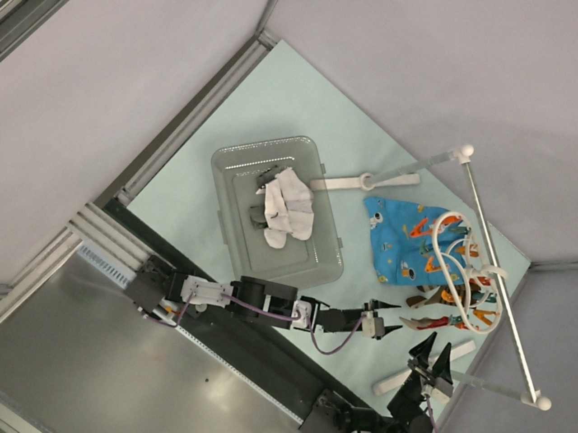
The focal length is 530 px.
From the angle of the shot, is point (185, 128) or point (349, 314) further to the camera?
point (185, 128)

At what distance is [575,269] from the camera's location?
1.614 meters

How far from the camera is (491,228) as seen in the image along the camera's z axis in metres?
1.736

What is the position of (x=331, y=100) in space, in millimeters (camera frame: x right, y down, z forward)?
(131, -360, 1635)

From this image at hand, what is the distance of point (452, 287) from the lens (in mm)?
1209

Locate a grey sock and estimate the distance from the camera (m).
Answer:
[254, 216], 1.467 m

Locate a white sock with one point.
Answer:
[271,196]

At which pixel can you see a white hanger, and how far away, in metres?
(481,274), 1.196 metres

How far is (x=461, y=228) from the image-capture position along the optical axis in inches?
50.18

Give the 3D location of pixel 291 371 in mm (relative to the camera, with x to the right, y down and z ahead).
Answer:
(7, 439, 1484)

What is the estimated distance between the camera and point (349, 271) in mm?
1576

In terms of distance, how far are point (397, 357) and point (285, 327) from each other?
621mm

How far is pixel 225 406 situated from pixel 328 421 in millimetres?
297

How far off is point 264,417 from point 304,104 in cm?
91.8

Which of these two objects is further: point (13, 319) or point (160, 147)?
point (160, 147)

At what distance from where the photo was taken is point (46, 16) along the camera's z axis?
1.586 feet

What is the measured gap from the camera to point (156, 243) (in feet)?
4.754

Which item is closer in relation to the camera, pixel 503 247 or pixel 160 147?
pixel 160 147

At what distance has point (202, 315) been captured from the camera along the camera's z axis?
4.716ft

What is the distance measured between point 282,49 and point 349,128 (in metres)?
0.318
